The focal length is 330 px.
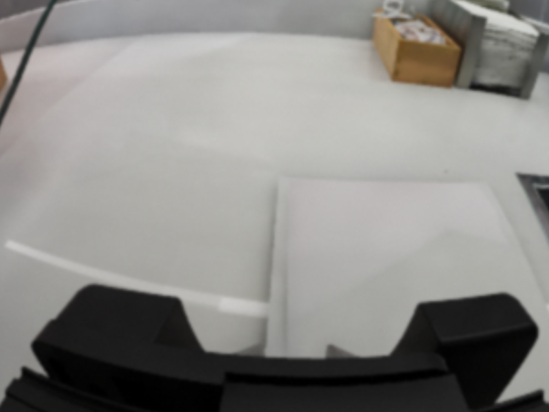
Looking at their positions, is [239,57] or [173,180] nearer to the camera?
[173,180]

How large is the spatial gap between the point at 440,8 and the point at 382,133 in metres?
0.297

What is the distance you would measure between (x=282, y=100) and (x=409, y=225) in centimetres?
21.0

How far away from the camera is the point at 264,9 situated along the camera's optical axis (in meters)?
0.508

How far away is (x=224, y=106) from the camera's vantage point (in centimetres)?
35.1

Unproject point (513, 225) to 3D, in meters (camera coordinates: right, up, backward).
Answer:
(0.196, -0.023, -0.222)

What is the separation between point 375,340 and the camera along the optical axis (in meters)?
0.166

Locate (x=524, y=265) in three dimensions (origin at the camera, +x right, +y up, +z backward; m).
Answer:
(0.178, -0.049, -0.187)

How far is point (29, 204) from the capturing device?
0.807 ft

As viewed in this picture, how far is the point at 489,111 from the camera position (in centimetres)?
34.9

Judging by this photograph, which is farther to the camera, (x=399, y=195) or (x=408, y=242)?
(x=399, y=195)

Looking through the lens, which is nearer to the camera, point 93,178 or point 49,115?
point 93,178

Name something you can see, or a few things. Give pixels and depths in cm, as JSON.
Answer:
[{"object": "white sheet", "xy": [277, 351], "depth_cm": 16.5}, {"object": "napkin holder", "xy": [446, 19], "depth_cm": 39.1}]

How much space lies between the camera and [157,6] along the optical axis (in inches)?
20.49

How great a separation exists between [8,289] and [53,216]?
76 millimetres

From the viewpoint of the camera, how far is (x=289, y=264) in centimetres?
20.3

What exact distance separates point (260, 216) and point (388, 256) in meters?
0.094

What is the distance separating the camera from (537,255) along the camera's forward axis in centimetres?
20.0
